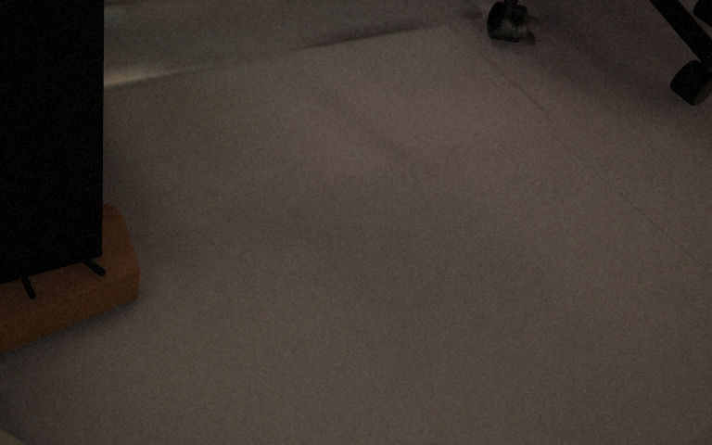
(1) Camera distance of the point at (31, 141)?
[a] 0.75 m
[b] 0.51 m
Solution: [b]
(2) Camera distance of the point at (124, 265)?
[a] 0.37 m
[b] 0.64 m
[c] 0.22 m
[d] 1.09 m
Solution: [b]
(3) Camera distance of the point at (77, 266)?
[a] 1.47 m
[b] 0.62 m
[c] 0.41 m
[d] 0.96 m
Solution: [b]
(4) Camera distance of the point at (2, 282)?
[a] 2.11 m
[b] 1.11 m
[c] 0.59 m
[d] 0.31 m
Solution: [c]
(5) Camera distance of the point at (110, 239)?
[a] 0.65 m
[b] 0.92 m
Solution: [a]
